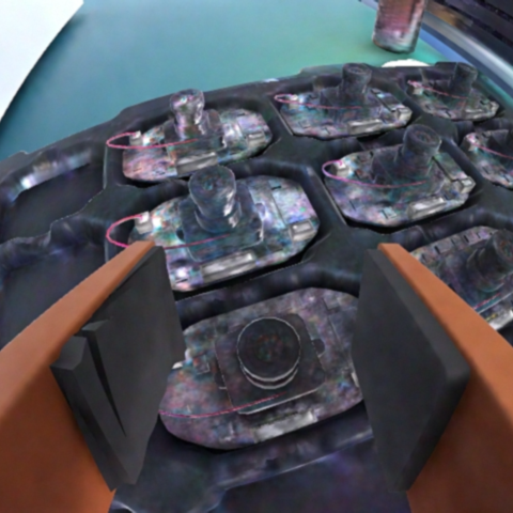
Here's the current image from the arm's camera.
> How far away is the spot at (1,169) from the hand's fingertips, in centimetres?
17.4
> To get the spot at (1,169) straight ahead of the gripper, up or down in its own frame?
up
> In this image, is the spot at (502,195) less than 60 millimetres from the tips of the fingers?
No.
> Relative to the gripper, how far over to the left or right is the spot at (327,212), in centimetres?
right: 2.0
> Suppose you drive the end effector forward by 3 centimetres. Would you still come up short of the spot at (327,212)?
Yes.
